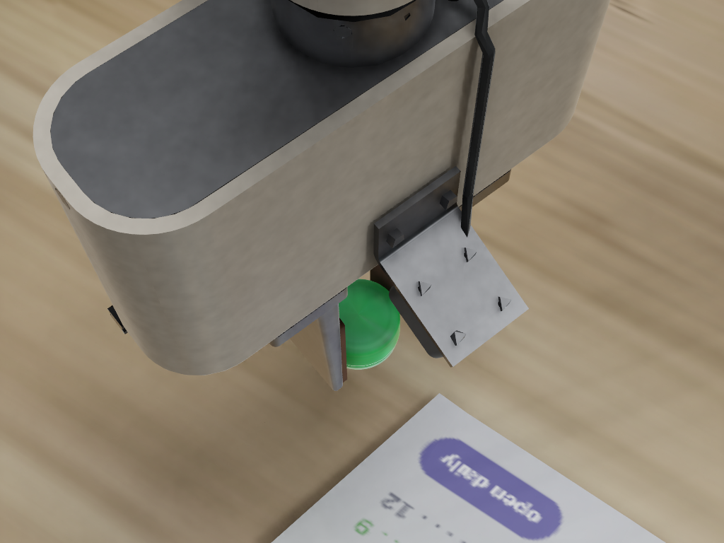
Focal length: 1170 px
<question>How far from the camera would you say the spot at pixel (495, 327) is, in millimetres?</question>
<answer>314 millimeters</answer>
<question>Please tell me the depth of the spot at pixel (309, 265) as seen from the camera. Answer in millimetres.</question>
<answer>289 millimeters</answer>
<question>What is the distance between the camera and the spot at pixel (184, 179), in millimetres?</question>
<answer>239 millimeters</answer>
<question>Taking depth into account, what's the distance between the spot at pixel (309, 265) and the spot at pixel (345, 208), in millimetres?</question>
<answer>20 millimeters</answer>
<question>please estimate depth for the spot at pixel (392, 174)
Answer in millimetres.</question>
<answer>281 millimeters</answer>
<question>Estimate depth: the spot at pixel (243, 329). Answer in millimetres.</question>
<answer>292 millimeters</answer>
